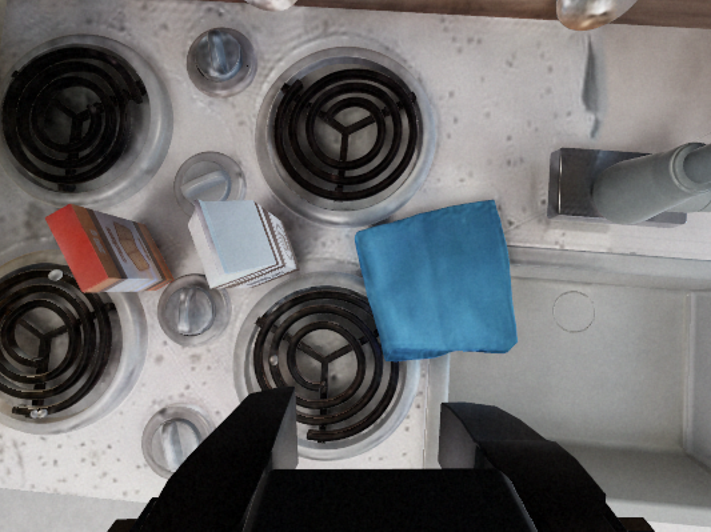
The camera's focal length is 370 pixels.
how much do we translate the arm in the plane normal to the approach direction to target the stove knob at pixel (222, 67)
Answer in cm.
left 10 and up 16
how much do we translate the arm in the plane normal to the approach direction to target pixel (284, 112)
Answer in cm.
left 6 and up 12
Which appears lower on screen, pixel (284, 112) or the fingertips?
the fingertips
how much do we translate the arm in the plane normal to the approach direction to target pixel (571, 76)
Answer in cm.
right 16 and up 15
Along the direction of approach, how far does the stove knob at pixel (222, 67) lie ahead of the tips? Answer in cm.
20
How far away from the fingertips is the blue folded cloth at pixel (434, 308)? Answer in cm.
16
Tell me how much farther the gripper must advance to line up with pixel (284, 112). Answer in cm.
19
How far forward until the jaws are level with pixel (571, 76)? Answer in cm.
21
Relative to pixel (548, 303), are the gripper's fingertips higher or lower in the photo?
lower
